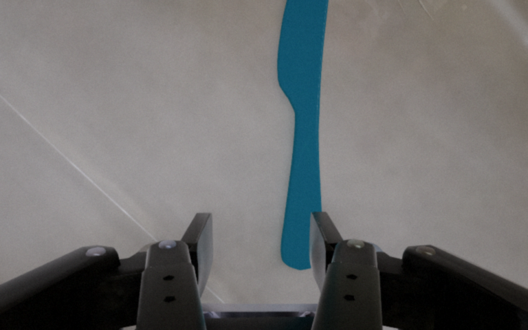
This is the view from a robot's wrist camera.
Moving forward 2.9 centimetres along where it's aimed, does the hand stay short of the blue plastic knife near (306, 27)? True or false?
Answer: true
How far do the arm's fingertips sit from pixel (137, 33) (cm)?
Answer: 12.5
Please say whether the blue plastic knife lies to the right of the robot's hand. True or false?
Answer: true
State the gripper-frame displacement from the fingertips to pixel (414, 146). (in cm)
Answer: right 8.2 / up 3.3 / forward 4.6
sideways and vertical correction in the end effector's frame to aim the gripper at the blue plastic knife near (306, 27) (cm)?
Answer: right 2.3 / up 9.3
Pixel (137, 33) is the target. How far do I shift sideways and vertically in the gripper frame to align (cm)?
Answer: left 6.6 / up 9.2
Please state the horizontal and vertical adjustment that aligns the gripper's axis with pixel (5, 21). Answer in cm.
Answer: left 13.7 / up 9.9
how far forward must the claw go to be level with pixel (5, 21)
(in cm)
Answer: 5.7
